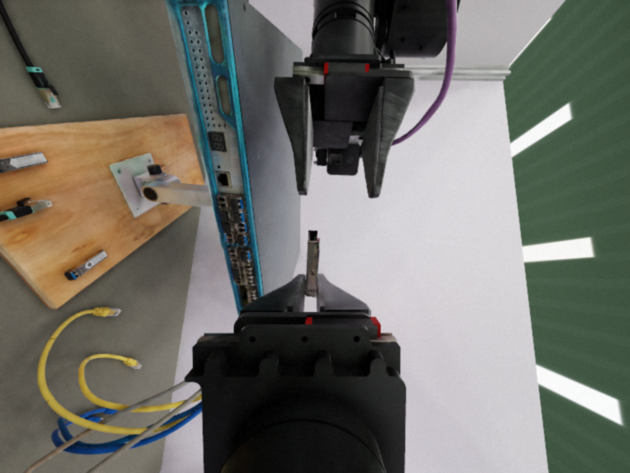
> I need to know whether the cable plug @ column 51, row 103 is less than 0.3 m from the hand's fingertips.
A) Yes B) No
B
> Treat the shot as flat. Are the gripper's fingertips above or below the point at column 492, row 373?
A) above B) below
A
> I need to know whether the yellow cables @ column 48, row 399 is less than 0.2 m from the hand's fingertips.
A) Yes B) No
B
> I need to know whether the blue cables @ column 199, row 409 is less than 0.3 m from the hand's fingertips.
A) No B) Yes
B
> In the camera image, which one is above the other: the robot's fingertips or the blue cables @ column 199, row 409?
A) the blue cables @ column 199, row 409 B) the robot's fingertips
B
